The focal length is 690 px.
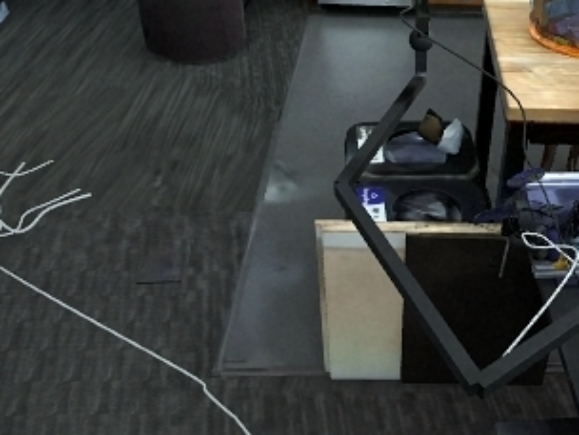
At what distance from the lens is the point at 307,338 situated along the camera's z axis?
2.29 metres

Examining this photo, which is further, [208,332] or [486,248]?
[208,332]

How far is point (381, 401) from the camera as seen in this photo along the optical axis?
2078 millimetres

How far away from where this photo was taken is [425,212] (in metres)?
1.98

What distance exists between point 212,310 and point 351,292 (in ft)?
2.19

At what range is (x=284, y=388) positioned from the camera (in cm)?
215.6

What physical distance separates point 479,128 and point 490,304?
61.4 centimetres

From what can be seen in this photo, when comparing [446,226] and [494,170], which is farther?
[494,170]

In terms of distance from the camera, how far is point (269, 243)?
8.685 feet

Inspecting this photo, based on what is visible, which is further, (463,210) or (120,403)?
(120,403)

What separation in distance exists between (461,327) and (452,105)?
5.377 feet

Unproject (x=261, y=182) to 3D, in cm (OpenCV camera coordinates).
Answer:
(-10.1, -14.6, 292.6)

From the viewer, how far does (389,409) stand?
6.741ft

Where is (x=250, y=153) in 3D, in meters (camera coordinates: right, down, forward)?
(-0.155, -0.278, 3.093)

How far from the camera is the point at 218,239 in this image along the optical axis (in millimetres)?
2688

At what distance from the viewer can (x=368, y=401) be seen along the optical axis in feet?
6.84

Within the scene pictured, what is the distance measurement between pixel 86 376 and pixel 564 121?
158.8 cm
